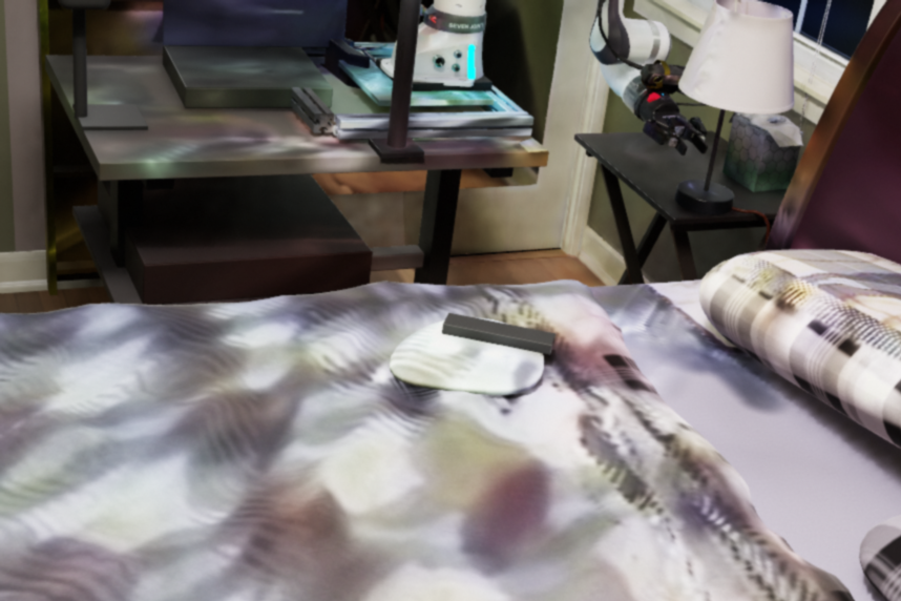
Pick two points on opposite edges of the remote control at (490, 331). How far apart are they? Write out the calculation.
True span ≈ 17.4 cm
Endpoints: (443, 322), (553, 344)
Span in pixels = √((553 - 443)² + (344 - 322)²) = 112 px
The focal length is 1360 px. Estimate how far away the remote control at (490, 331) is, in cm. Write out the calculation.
Depth = focal length × true span / span in pixels = 1360 × 17.4 / 112 = 211.3 cm
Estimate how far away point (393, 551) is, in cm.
166.9
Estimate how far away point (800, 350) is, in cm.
203.9
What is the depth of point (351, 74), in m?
2.914
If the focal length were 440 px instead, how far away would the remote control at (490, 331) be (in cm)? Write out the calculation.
Depth = focal length × true span / span in pixels = 440 × 17.4 / 112 = 68.4 cm
